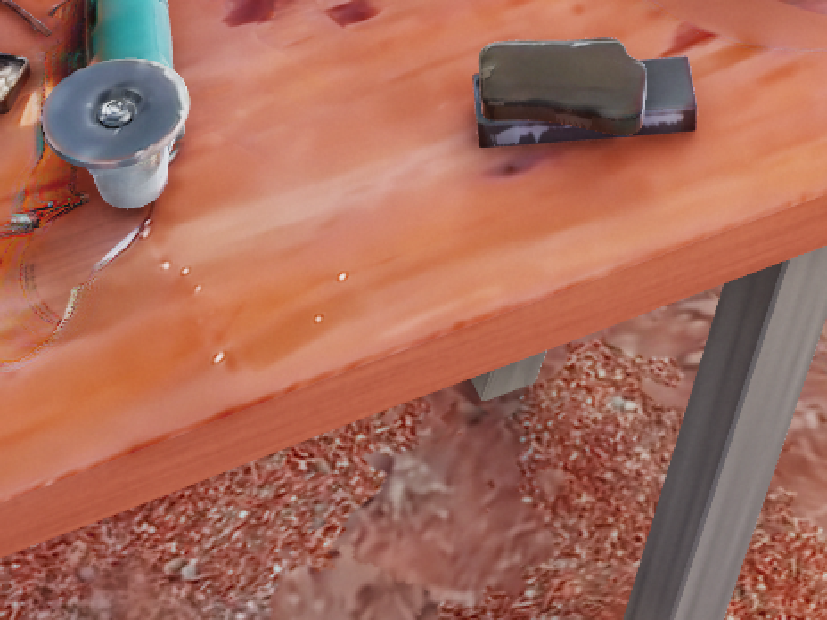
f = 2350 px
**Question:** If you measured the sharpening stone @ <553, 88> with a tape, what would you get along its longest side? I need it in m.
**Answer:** 0.11 meters

